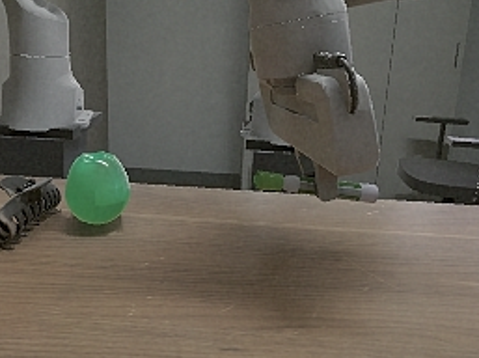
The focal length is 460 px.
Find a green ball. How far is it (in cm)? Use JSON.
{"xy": [88, 185], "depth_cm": 46.8}
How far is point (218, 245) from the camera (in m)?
0.467
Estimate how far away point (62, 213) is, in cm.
52.6
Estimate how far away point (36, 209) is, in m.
0.468
